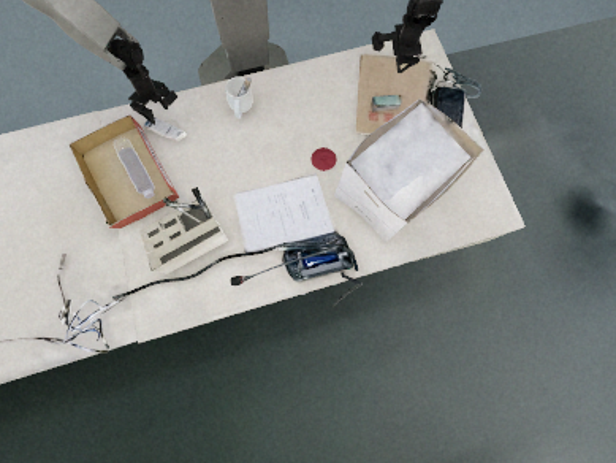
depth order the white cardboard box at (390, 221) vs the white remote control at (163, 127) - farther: white remote control
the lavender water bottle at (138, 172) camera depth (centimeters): 101.4
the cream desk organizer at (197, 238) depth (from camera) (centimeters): 102.7
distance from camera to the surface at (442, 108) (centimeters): 116.5
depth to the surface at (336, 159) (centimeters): 113.0
